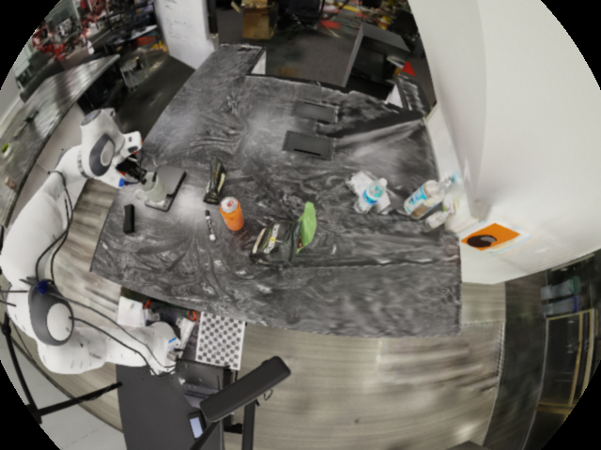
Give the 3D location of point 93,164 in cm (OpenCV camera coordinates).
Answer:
(-49.7, -14.5, 37.0)

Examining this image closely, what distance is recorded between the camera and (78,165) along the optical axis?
35.3 cm

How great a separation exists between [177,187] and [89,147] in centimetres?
46.1

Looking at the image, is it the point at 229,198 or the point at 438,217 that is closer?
the point at 229,198

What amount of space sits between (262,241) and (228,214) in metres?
0.135

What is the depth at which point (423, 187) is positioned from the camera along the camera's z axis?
0.801 metres

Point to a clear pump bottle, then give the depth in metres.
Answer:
[414,209], 0.877 metres

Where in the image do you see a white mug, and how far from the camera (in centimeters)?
(155,196), 70.1 centimeters

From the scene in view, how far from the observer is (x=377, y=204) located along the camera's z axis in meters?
0.910

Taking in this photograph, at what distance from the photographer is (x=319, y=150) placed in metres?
0.989

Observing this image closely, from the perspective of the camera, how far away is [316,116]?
3.521ft

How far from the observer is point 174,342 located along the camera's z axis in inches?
29.64

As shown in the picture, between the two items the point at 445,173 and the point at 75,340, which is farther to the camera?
the point at 445,173

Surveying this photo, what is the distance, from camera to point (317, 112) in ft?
3.562

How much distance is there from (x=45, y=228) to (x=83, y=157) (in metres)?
0.221

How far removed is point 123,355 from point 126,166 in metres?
0.555

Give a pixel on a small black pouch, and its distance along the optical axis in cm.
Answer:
[209, 195], 78.3 cm

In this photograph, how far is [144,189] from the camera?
69.5 cm

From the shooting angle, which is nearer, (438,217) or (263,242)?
(263,242)

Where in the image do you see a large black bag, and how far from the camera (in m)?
(283, 235), 0.674 m

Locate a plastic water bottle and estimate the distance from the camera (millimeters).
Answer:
(365, 199), 806 millimeters

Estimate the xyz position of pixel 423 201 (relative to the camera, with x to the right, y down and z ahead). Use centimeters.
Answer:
(49.1, -9.5, 80.9)
